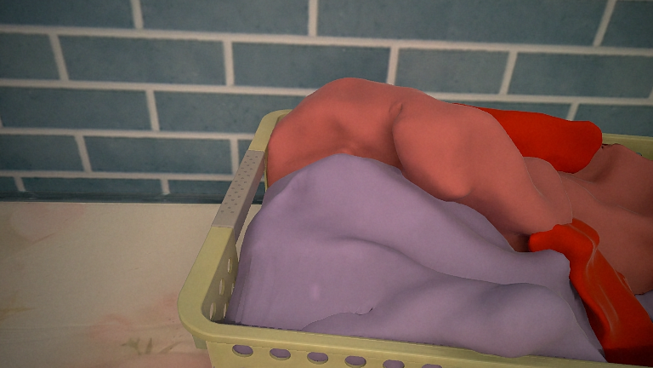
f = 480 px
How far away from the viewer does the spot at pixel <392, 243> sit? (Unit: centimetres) roughly 23.0 centimeters
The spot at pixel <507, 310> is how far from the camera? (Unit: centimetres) roughly 16.6 centimeters
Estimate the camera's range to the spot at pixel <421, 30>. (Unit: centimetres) roughly 35.6 centimeters
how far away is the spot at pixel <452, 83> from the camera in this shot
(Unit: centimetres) roughly 38.0 centimeters
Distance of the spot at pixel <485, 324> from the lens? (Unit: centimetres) roughly 16.9 centimeters
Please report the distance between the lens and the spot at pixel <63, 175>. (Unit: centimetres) roughly 41.4 centimeters
